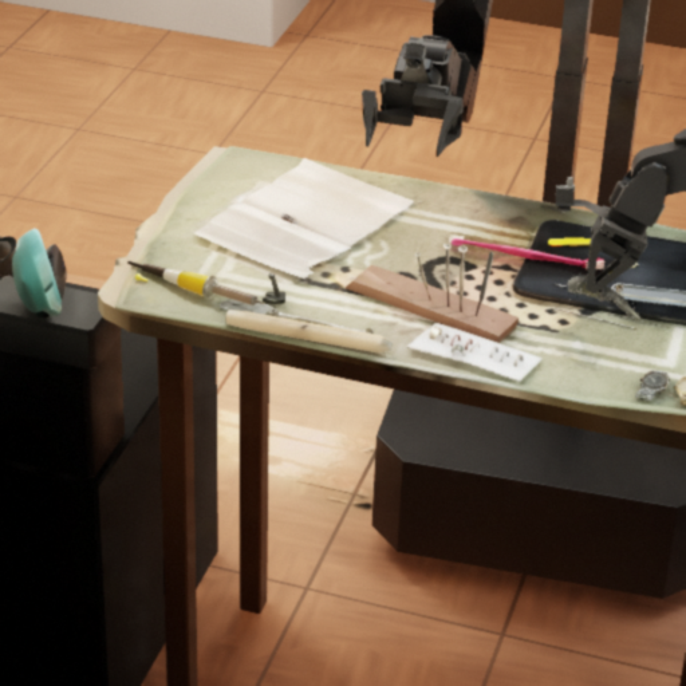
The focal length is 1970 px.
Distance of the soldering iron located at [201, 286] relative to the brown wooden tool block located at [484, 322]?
0.40 metres
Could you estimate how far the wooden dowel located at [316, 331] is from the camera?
2.66 metres
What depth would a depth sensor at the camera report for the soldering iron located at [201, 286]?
2.75 metres
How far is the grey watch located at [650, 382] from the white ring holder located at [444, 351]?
0.28 metres
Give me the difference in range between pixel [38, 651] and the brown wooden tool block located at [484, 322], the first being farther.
0.46 metres
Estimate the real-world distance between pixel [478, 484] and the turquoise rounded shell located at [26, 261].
1.03 metres
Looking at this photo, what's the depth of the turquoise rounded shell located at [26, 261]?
2.77 metres
